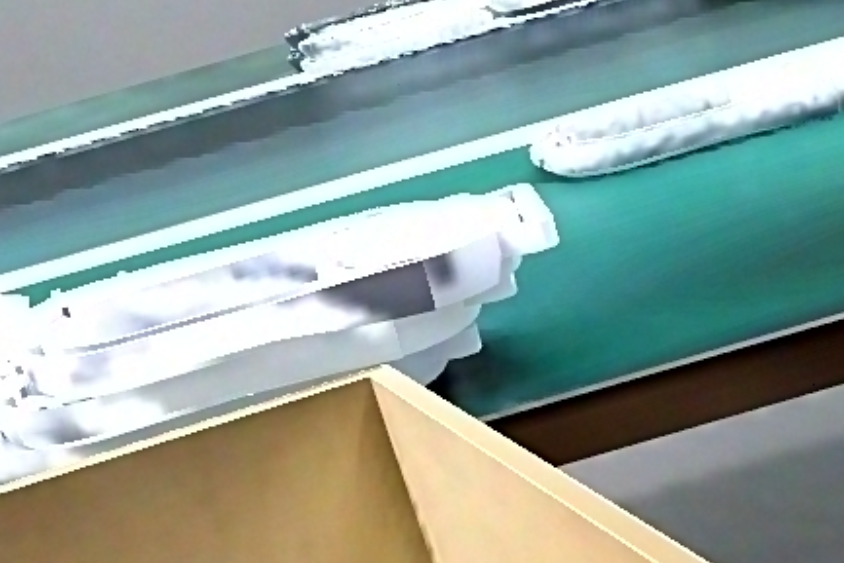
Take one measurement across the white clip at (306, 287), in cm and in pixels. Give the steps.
Actual size ≈ 16.6 cm
Endpoints: (11, 364), (554, 224)
Apparent size = √((554 − 11)² + (364 − 224)²) = 561 px
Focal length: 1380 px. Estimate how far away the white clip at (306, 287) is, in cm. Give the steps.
Distance = focal length × actual size / apparent size = 1380 × 16.6 / 561 = 40.8 cm
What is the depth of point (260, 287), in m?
0.453
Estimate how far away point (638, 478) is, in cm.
187.1
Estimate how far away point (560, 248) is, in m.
0.531
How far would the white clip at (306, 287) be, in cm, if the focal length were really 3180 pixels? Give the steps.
Distance = focal length × actual size / apparent size = 3180 × 16.6 / 561 = 94.1 cm
